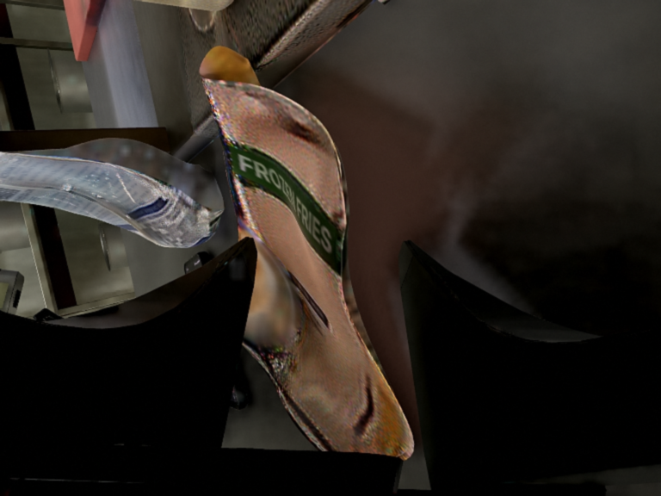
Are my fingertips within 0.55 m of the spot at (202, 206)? Yep.
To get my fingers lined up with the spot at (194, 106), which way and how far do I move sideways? 0.112 m to the left.
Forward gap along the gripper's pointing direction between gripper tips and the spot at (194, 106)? ~0.181 m.
